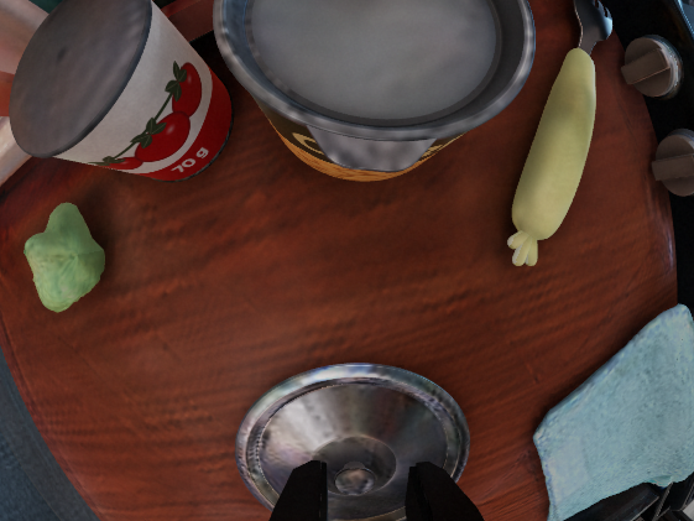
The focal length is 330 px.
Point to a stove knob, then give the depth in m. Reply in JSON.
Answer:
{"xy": [653, 81], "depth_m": 0.086}

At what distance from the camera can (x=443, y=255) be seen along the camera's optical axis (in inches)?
4.32

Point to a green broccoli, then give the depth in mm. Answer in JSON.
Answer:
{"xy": [56, 276], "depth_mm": 80}

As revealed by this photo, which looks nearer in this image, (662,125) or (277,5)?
(277,5)

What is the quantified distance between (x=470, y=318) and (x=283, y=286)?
0.068m

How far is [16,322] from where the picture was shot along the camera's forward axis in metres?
0.107

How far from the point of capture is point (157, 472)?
0.388ft

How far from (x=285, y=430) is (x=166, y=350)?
0.056m

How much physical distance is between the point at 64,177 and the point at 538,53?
0.694 feet

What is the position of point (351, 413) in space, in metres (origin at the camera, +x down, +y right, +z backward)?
(0.058, 0.002, -0.113)

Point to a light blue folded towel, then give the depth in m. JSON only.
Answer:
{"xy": [637, 407], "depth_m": 0.107}

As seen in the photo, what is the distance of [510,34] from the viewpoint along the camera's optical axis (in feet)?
0.172

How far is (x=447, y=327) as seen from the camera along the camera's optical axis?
113mm

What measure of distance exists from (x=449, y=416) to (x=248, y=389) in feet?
0.258

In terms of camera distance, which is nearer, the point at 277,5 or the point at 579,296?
the point at 277,5

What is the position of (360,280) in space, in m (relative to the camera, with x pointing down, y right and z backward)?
(0.007, 0.005, -0.110)

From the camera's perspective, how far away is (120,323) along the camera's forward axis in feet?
0.358

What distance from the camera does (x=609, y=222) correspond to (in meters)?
0.111

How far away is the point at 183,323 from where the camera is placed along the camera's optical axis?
0.360 feet

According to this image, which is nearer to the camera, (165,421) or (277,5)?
(277,5)
